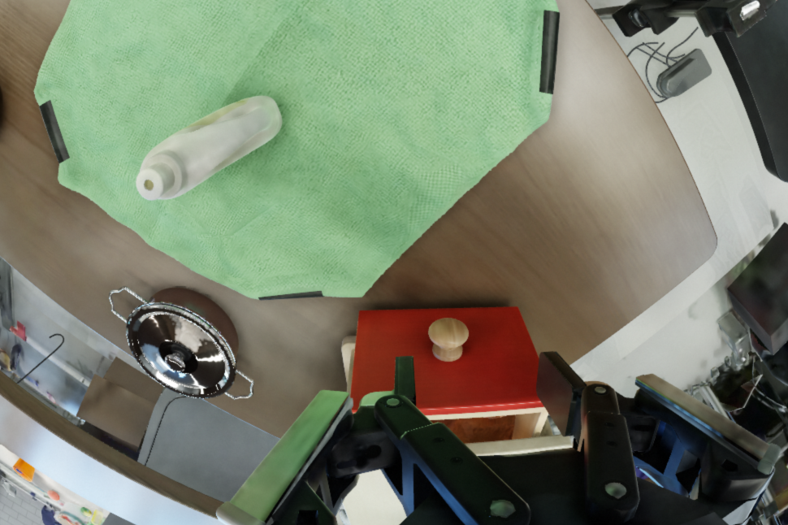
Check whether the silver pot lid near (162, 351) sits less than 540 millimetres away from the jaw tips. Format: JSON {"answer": true}
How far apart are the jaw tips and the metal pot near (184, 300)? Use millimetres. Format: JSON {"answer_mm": 213}
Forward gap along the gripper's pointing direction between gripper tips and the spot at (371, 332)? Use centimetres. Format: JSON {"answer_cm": 8.2}
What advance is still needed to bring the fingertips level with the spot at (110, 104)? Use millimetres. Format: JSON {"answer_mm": 50}
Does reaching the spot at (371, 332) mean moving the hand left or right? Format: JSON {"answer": "left"}
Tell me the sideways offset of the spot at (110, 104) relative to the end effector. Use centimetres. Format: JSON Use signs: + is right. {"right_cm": -21.9}
